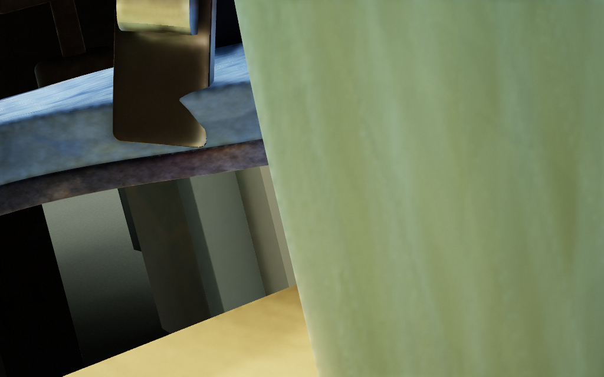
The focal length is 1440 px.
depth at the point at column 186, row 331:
464 mm
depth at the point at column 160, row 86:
323 mm
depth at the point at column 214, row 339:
450 mm
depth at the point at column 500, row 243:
133 mm
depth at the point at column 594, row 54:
127 mm
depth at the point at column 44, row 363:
1400 mm
